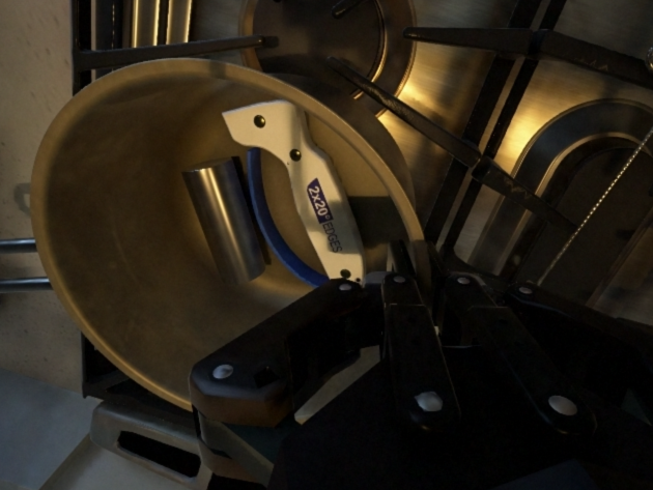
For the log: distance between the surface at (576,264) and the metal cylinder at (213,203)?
0.279 metres

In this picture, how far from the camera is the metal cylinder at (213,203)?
0.225 metres

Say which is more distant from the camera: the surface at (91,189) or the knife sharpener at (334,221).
the knife sharpener at (334,221)

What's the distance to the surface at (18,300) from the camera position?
0.417 metres

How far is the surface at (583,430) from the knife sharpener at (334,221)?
0.179 metres

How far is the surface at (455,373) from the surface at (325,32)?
0.240 metres

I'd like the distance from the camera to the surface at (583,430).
0.063 metres

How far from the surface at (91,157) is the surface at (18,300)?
0.347 metres

